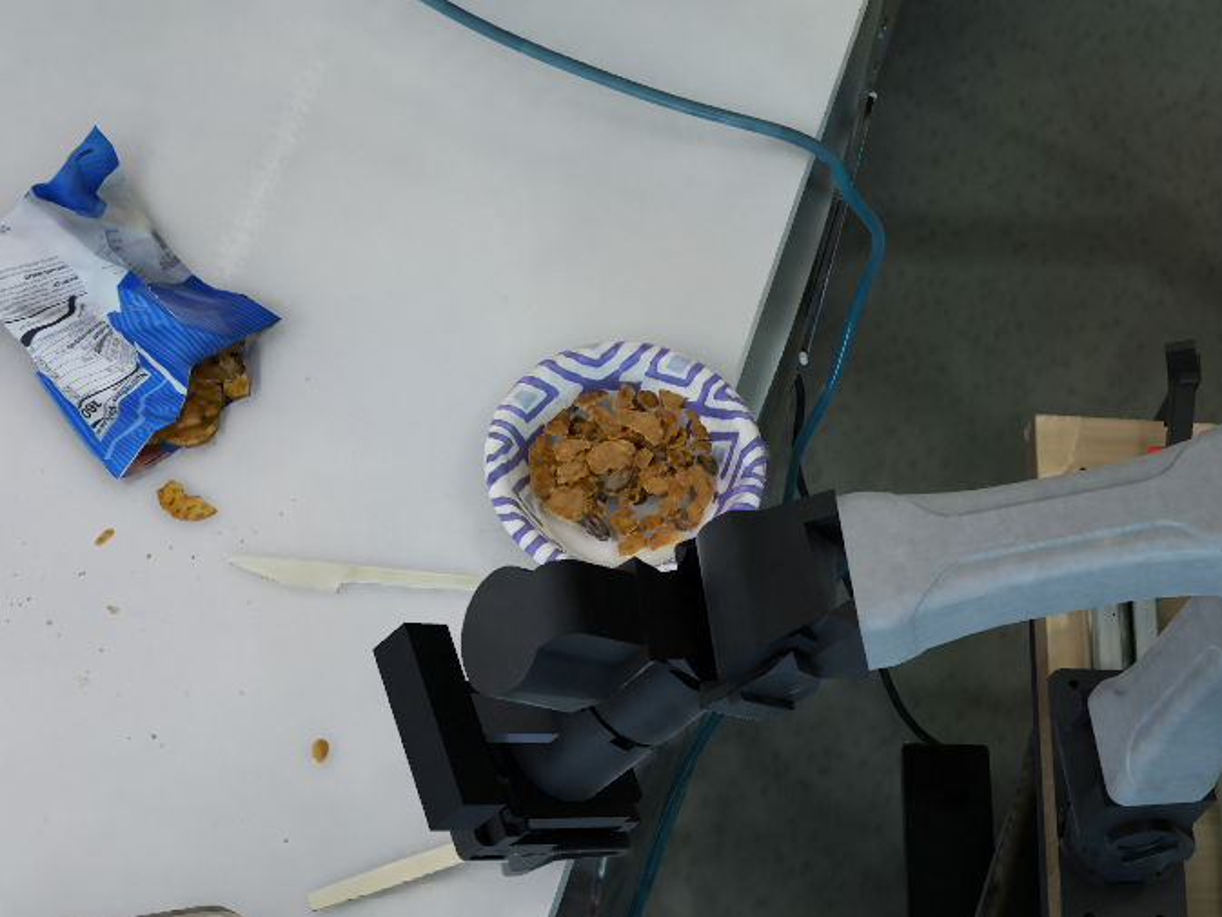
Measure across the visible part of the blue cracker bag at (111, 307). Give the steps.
Actual size ≈ 14.1 cm
Opposite edges: (14, 207), (194, 394)
Size in the image = √((194 − 14)² + (394 − 207)²) = 260 px
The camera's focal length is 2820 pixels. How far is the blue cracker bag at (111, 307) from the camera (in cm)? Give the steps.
Depth = focal length × actual size / size in the image = 2820 × 14.1 / 260 = 152.9 cm
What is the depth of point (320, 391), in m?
1.576
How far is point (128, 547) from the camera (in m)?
1.524
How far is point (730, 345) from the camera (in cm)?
161.0
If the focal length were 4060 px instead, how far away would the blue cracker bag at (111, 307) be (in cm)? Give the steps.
Depth = focal length × actual size / size in the image = 4060 × 14.1 / 260 = 220.2 cm
